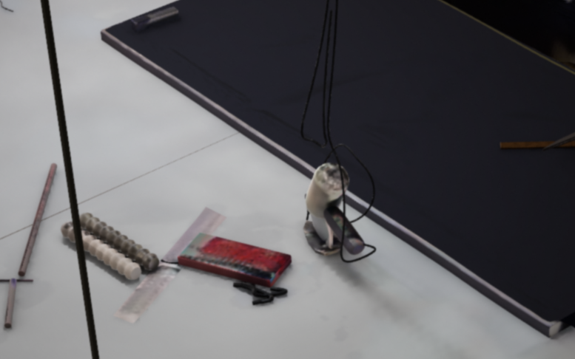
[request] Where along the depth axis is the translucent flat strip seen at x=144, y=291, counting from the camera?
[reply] The range from the camera to the translucent flat strip seen at x=144, y=291 is 378 centimetres.
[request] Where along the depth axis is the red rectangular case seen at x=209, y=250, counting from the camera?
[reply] The range from the camera to the red rectangular case seen at x=209, y=250 is 385 centimetres.
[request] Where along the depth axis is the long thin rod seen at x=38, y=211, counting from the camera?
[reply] The range from the camera to the long thin rod seen at x=38, y=211 is 403 centimetres.
